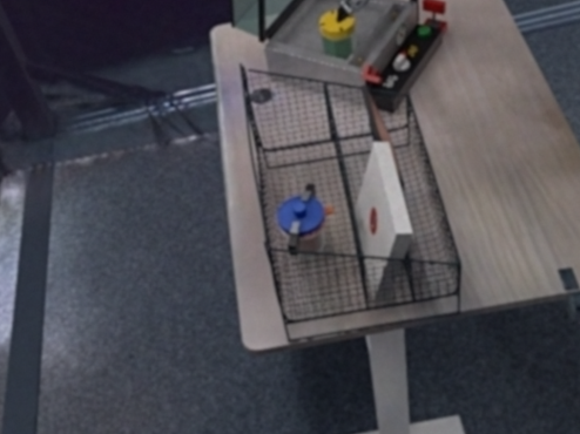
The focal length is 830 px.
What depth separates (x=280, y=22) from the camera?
154.6 cm

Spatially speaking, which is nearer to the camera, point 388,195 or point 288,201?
point 388,195

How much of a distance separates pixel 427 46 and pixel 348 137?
28.0cm

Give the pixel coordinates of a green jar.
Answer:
(339, 51)

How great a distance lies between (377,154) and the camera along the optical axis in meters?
1.155

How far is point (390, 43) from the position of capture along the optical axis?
4.915ft

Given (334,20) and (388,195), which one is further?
(334,20)

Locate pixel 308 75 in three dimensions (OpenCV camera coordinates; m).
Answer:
(0.034, -0.260, 1.518)

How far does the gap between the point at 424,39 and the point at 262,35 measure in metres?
0.305

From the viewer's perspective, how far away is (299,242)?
3.923 ft

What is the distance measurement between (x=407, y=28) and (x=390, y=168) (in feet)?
1.663

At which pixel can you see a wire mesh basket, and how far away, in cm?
[358,256], 106.7 cm

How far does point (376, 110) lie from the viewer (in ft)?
4.250

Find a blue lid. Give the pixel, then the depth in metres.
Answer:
(288,214), 1.211 metres

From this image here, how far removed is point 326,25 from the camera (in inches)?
57.33

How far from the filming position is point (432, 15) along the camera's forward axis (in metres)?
1.575

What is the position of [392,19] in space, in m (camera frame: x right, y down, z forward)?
(0.194, -0.373, 1.561)

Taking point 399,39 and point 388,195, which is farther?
point 399,39

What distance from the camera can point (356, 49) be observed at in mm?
1483

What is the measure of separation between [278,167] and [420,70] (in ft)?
1.093
